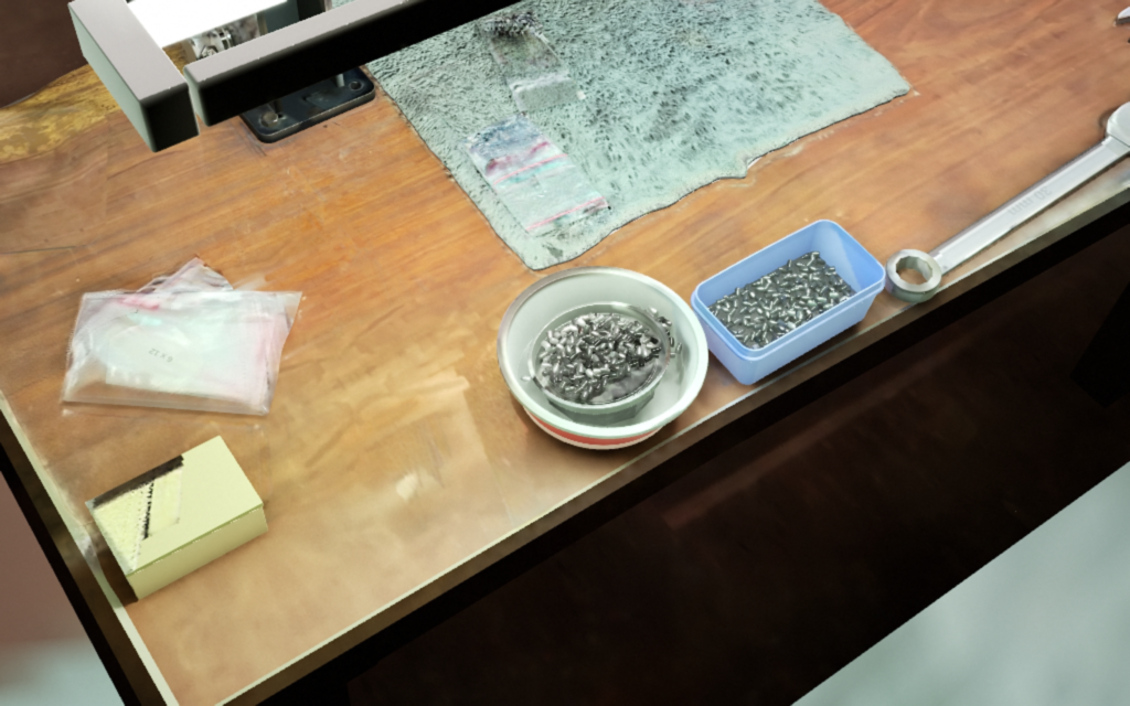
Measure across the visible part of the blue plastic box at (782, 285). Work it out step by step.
Actual span ≈ 8.2 cm
Opposite edges: (761, 249), (817, 345)
Span in pixels = sqrt((817 - 761)^2 + (345 - 249)^2) = 111 px
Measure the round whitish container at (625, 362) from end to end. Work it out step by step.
Actual span ≈ 10.1 cm
Opposite edges: (527, 357), (669, 357)
Span in pixels = 669 - 527 = 142 px
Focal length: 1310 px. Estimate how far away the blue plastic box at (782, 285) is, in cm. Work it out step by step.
Depth = focal length * actual span / span in pixels = 1310 * 8.2 / 111 = 96.8 cm
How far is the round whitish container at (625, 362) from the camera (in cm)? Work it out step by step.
Depth = focal length * actual span / span in pixels = 1310 * 10.1 / 142 = 93.2 cm
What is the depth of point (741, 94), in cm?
112.8
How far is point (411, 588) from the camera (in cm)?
84.1
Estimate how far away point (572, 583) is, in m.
1.681
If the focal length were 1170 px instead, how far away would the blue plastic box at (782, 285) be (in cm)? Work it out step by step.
Depth = focal length * actual span / span in pixels = 1170 * 8.2 / 111 = 86.4 cm
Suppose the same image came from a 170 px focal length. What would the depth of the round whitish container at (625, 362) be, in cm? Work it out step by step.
Depth = focal length * actual span / span in pixels = 170 * 10.1 / 142 = 12.1 cm
